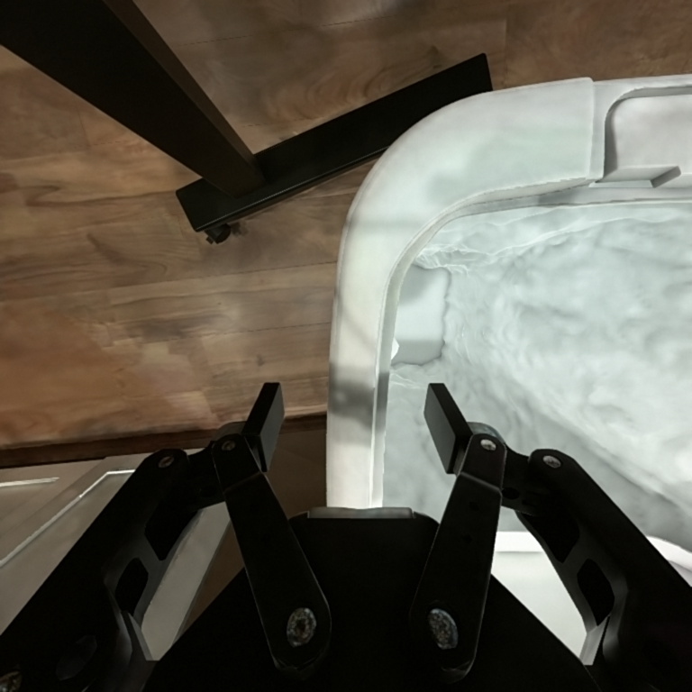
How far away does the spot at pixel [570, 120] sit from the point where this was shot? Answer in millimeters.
106 millimeters.

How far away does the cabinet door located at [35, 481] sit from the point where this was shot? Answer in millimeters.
638 millimeters.

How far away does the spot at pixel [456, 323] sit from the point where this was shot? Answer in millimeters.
636 millimeters.

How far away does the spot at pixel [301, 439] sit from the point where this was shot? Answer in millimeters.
663 millimeters.

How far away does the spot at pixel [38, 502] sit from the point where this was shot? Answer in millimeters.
563 millimeters.

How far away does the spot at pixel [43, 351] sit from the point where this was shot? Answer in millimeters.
727 millimeters.

